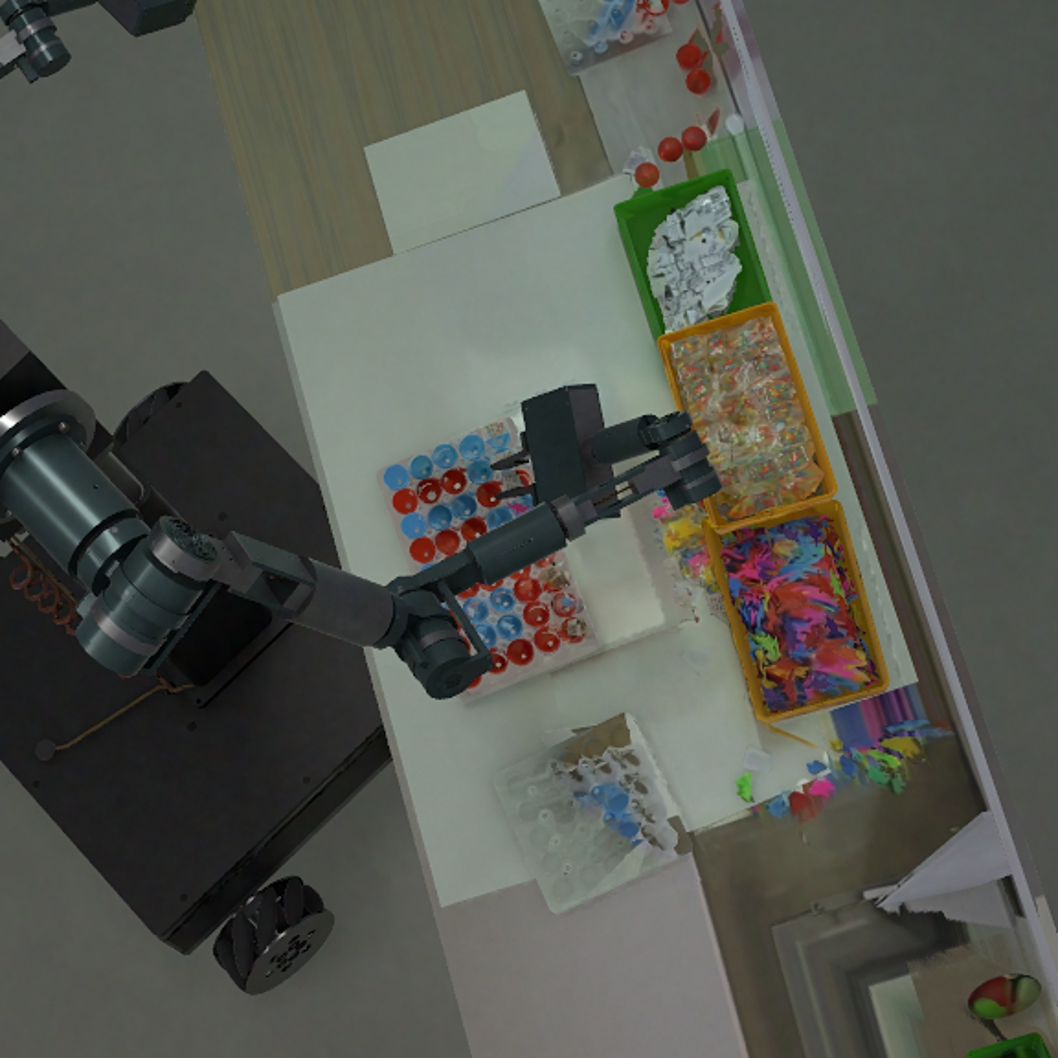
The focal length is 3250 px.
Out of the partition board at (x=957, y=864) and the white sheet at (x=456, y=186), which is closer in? The partition board.
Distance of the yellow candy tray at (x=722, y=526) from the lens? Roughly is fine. ~3.6 m.
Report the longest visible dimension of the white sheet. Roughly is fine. ~0.2 m.
